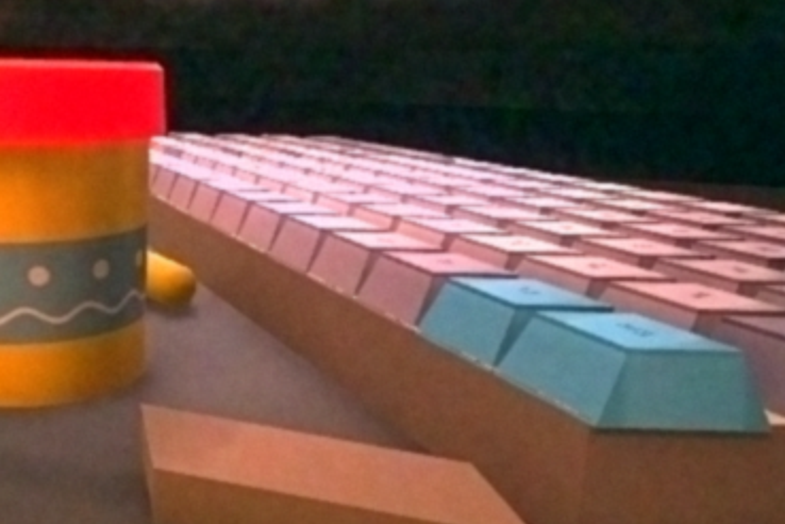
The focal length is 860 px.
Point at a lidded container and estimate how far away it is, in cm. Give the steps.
Pixel: (15, 282)
Edge pixels: (12, 59), (12, 406)
Size in the image = 406 − 59 = 347 px
Real size ≈ 5.2 cm
Depth = focal length × real size / size in the image = 860 × 5.2 / 347 = 12.9 cm
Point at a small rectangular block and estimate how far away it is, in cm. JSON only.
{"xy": [447, 499], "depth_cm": 9.3}
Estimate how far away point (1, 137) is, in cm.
11.8
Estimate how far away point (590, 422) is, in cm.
9.2
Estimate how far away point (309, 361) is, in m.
0.159
